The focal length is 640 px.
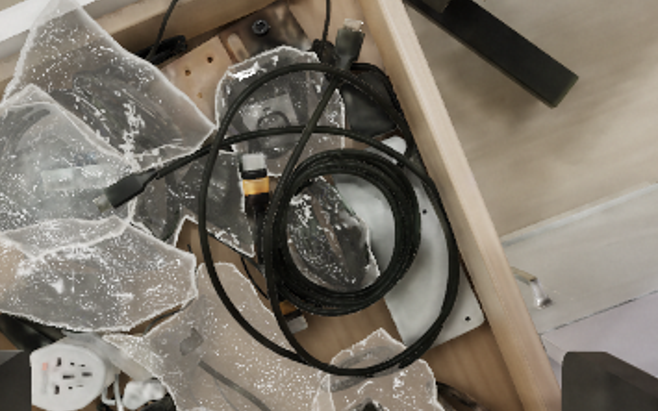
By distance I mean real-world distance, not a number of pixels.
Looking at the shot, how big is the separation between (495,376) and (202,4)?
38.1 cm

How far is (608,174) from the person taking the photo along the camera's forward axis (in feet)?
4.233

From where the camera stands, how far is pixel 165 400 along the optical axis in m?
0.515

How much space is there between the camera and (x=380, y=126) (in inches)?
20.16

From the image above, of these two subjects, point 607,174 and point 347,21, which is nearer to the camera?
point 347,21

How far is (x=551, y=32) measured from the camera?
1.285m

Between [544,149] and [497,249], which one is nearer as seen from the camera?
[497,249]

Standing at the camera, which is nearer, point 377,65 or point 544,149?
point 377,65

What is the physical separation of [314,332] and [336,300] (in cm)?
6.2

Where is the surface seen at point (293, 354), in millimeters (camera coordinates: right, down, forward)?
(-29, 118, 508)

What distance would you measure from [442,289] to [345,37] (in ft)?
0.705

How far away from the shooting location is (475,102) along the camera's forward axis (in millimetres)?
1287

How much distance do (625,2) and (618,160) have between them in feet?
1.007

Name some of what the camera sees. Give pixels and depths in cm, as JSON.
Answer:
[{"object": "travel adapter", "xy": [73, 367], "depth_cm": 49.6}]

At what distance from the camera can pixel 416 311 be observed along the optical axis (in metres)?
0.526

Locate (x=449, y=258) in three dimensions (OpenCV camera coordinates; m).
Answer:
(0.093, 0.041, 0.508)

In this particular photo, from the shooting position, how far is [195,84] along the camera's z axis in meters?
0.521

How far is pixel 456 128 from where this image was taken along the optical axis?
1.288 metres
